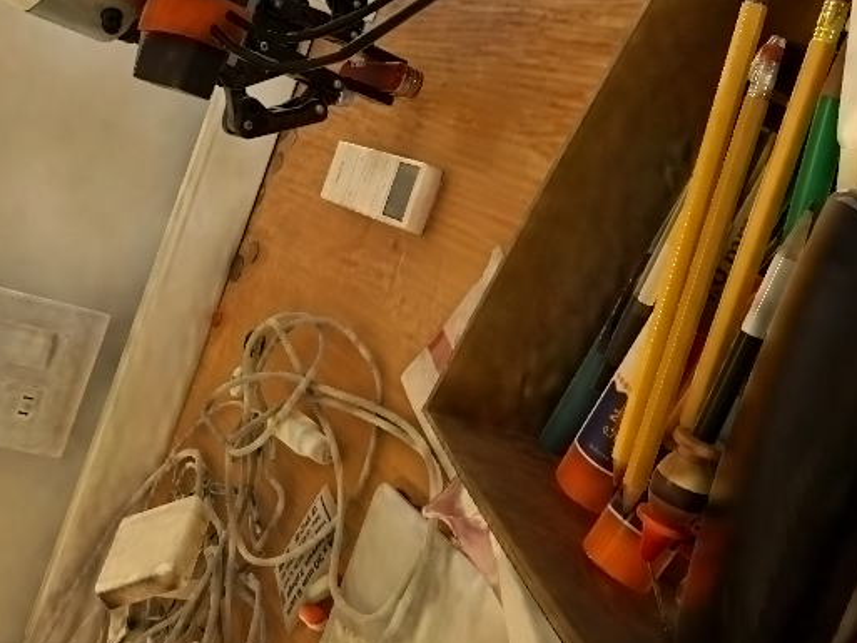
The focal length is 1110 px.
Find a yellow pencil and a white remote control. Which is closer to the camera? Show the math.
Yellow pencil: at (737, 171), depth ≈ 35.0 cm
White remote control: at (373, 181), depth ≈ 71.7 cm
Compare the depths: 35.0 < 71.7
Closer to the camera: yellow pencil
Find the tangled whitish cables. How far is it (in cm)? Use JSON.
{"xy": [216, 568], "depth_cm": 72.1}
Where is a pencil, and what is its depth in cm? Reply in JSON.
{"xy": [684, 488], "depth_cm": 33.5}
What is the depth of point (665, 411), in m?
0.35
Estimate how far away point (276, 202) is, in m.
0.88
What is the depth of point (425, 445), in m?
0.59
